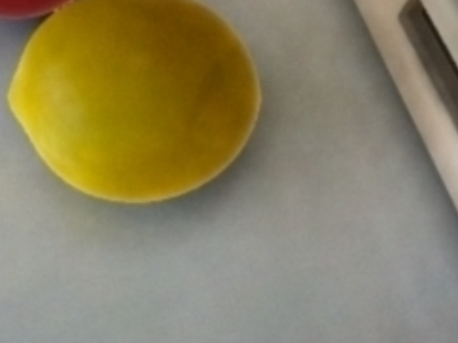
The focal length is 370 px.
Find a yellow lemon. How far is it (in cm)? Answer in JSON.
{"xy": [178, 93], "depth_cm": 7.2}
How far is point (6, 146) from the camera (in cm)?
12.4
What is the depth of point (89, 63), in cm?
6.9
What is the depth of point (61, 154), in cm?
7.8
